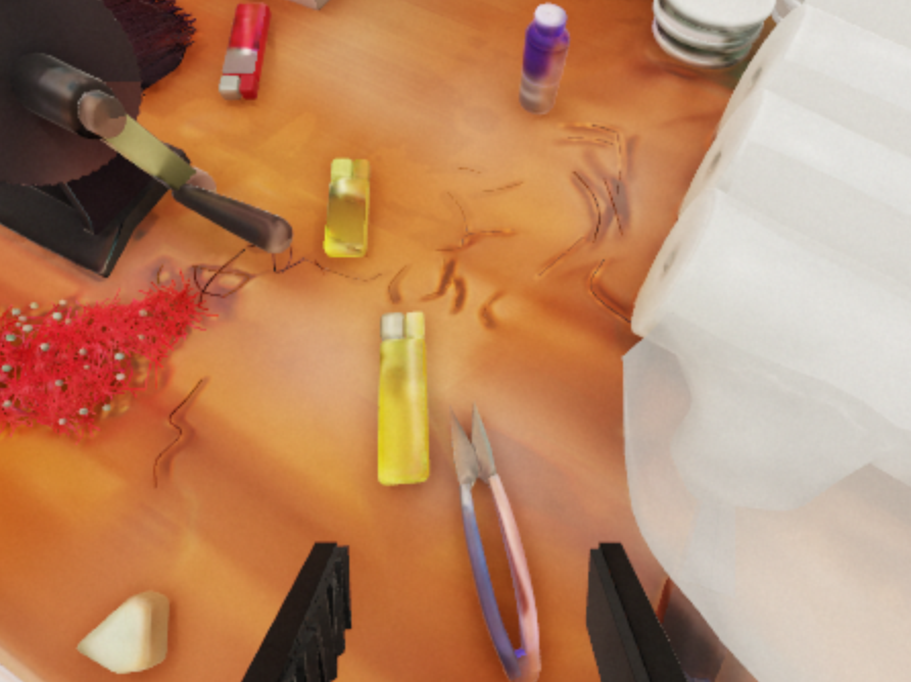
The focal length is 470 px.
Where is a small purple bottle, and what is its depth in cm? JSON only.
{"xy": [552, 56], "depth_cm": 24.7}
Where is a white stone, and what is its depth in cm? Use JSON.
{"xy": [131, 644], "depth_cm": 16.9}
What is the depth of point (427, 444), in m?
0.20
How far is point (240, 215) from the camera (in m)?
0.20
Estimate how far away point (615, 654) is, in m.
0.11
